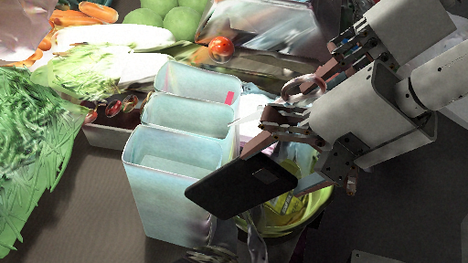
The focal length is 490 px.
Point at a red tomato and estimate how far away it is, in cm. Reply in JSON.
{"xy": [222, 45], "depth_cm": 110.9}
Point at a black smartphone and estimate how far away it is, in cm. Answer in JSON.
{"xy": [247, 178], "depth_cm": 59.5}
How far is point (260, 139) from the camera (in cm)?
53.1
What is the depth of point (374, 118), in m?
0.438
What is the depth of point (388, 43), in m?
0.631
